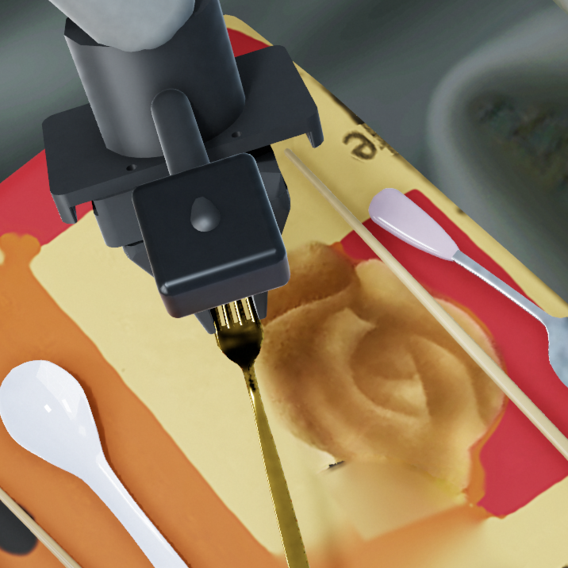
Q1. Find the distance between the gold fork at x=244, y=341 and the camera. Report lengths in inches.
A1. 20.2

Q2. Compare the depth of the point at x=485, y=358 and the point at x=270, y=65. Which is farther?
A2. point at x=485, y=358

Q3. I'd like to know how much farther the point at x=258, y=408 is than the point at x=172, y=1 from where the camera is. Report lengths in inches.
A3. 4.1

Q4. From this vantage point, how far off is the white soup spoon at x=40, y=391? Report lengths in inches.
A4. 23.1

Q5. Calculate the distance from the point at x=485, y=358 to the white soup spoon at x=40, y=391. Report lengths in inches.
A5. 8.8

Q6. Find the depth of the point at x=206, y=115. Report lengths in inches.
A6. 16.8

